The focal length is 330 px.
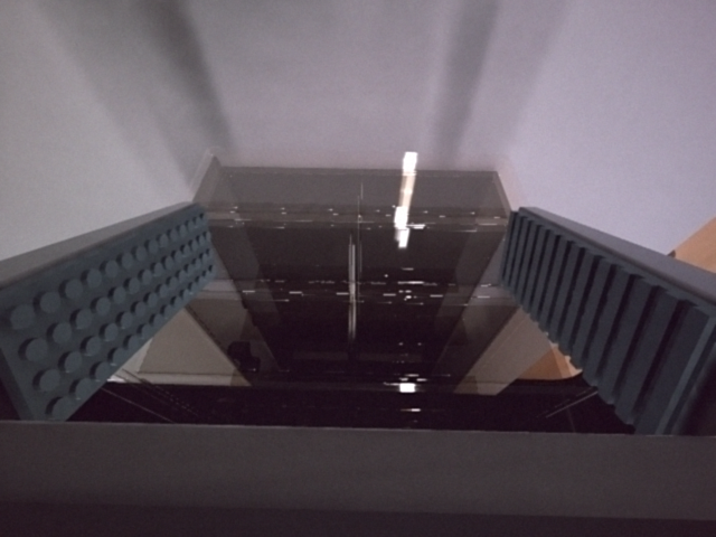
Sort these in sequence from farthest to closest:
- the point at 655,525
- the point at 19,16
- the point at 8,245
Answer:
the point at 8,245, the point at 19,16, the point at 655,525

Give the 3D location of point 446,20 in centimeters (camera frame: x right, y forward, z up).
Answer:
(2.8, 10.6, 7.9)

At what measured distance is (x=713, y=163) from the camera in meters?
0.145

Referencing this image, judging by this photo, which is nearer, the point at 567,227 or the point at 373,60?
the point at 567,227

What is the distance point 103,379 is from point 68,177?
0.509 ft

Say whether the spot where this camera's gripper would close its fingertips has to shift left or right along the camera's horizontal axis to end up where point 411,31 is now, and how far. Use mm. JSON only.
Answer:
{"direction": "right", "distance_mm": 17}

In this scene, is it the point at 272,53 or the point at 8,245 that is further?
the point at 8,245

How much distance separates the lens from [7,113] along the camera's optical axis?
0.446 feet

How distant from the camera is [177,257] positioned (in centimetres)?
7.9

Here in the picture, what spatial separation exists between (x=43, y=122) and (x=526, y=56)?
0.191m

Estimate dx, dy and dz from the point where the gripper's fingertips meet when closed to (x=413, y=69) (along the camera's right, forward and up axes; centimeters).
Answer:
(2.0, 0.7, 5.8)

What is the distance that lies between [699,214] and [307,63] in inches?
7.98

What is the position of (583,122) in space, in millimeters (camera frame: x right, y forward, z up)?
(90, 132, 58)

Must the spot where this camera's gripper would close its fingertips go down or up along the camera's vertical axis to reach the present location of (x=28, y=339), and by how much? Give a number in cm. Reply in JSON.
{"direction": "down", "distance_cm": 2.2}

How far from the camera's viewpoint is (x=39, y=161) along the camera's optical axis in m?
0.155

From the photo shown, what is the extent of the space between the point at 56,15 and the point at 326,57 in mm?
88

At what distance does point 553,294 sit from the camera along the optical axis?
0.235ft

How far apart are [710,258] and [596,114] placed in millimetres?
189

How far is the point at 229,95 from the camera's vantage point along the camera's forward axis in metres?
0.127

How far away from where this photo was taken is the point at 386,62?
0.381 ft

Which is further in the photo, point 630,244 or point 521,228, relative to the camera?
point 521,228

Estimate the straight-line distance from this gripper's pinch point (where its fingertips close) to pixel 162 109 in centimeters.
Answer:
9.6

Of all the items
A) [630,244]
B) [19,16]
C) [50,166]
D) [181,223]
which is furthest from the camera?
[50,166]

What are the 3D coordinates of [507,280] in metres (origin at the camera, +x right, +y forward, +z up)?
(0.042, 0.094, -0.003)

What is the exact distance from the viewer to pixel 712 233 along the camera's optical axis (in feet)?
0.685

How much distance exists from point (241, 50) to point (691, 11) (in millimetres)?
144

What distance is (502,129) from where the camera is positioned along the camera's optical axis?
135mm
